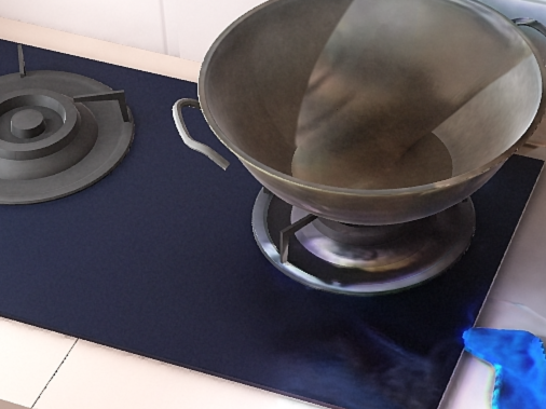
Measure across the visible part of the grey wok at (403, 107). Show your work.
True size ≈ 32.1 cm
Endpoints: (233, 22), (507, 159)
Apparent size = √((507 - 233)² + (159 - 22)²) = 306 px
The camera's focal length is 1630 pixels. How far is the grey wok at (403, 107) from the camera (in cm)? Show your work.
Distance = focal length · true size / apparent size = 1630 · 32.1 / 306 = 171.0 cm
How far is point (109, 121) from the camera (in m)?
1.87
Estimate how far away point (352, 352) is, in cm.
160.6
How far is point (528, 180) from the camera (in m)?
1.79
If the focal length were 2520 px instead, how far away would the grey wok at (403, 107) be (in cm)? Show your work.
Distance = focal length · true size / apparent size = 2520 · 32.1 / 306 = 264.4 cm
